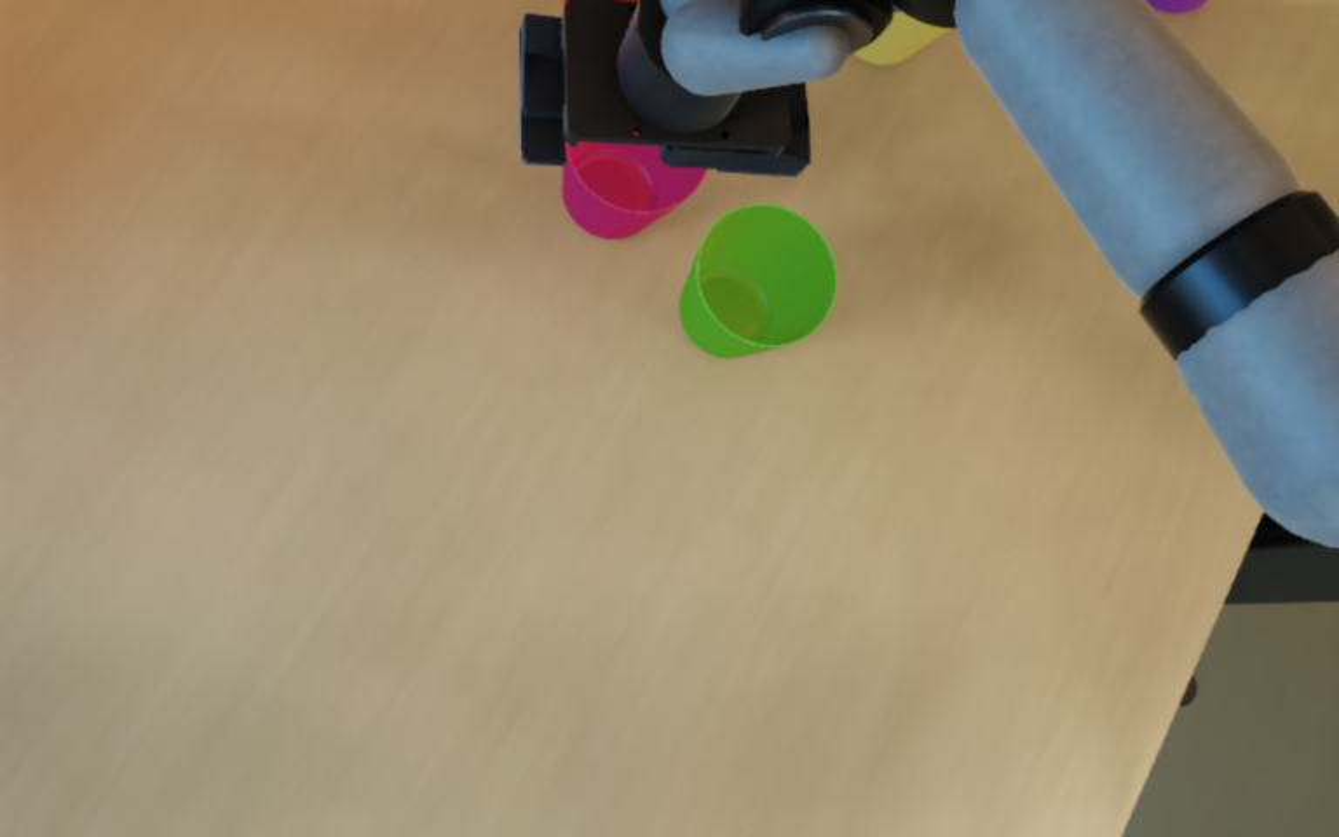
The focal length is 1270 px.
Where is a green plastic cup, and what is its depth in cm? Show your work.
Position in the image: (769, 260)
Endpoints: (735, 357), (791, 209)
Span in the image = √((791 - 735)² + (357 - 209)²) = 158 px
True span ≈ 8.6 cm
Distance = focal length × true span / span in the image = 1270 × 8.6 / 158 = 69.1 cm
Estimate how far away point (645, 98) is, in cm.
54.5
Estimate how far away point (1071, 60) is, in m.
0.403
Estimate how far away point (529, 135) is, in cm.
57.8
